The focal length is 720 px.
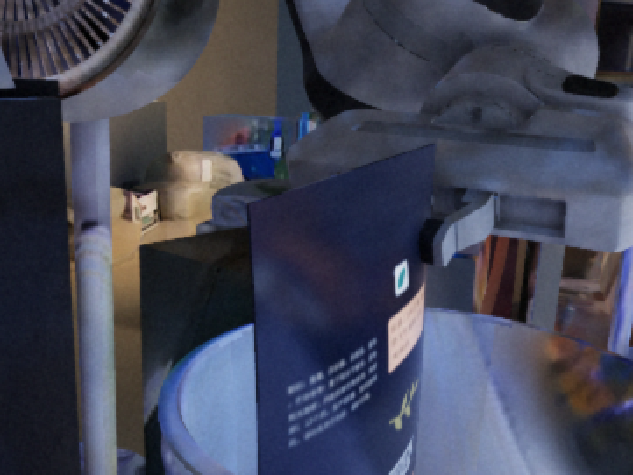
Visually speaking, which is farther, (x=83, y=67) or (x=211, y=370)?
(x=83, y=67)

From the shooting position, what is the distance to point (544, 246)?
1019mm

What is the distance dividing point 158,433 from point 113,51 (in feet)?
2.104

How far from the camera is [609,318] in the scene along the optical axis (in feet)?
4.312

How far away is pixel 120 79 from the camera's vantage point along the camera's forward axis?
545mm

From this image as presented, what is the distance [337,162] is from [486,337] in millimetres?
134

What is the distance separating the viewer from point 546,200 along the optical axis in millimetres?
363

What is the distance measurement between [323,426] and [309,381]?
0.024m

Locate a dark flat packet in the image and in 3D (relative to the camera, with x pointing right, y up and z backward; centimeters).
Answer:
[349,251], at (1.4, -0.6, -29.1)

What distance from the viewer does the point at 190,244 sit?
99.0 centimetres

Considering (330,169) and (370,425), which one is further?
(330,169)

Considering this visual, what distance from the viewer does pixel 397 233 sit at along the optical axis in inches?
12.79

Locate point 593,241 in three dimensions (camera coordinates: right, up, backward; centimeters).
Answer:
(13.9, -0.2, -35.4)

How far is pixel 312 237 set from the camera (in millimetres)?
271

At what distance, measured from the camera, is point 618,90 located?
400 millimetres

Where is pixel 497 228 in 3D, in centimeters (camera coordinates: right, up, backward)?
(9.6, 0.5, -37.8)

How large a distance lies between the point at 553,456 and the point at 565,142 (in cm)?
17.4

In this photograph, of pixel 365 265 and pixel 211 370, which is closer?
pixel 365 265
